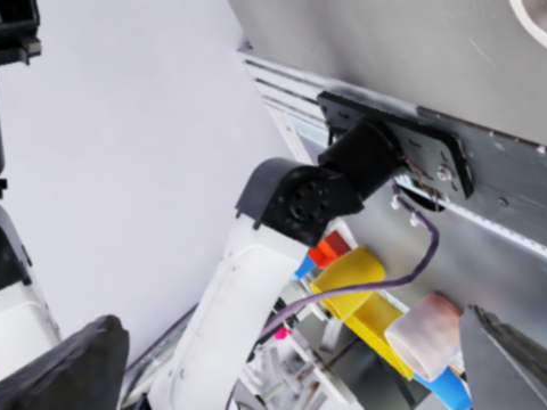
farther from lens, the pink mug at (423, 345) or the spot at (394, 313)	The spot at (394, 313).
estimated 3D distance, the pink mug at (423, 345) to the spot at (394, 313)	0.274 meters.
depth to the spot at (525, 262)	0.516 meters.
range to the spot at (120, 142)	0.762 meters.
